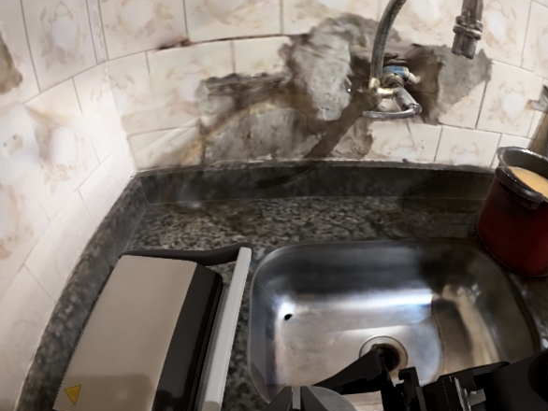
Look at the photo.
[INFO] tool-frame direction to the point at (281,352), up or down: down
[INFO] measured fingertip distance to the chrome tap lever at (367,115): 37.2 cm
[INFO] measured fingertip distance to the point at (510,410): 19.5 cm
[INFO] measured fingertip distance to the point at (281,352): 43.5 cm
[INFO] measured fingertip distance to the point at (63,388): 28.9 cm
